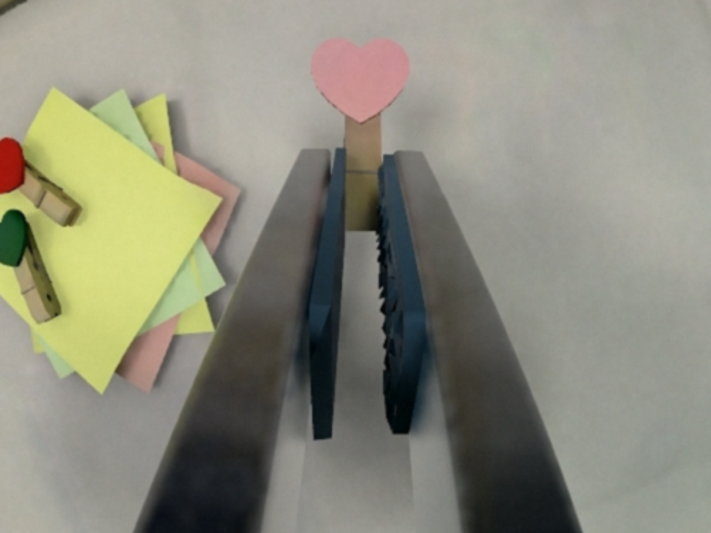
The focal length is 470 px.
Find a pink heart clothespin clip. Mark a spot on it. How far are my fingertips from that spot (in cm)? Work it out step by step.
Where the fingertips would meet: pixel (361, 195), depth ≈ 9.4 cm
Pink heart clothespin clip: pixel (379, 74), depth ≈ 8.6 cm
Forward = object depth - fingertip depth = 8.6 - 9.4 = -0.8 cm
Right of the fingertips ≈ 0.3 cm
Down from the fingertips ≈ -2.3 cm
Distance = √(forward² + right² + down²) = √((-0.8)² + 0.3² + (-2.3)²) = 2.5 cm
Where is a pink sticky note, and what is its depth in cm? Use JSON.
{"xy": [145, 360], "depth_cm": 14.8}
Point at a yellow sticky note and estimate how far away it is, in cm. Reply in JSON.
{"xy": [149, 111], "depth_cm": 14.2}
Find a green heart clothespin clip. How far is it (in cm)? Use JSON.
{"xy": [13, 227], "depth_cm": 12.9}
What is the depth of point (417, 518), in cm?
4.0
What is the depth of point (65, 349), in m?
0.14
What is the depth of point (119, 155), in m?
0.14
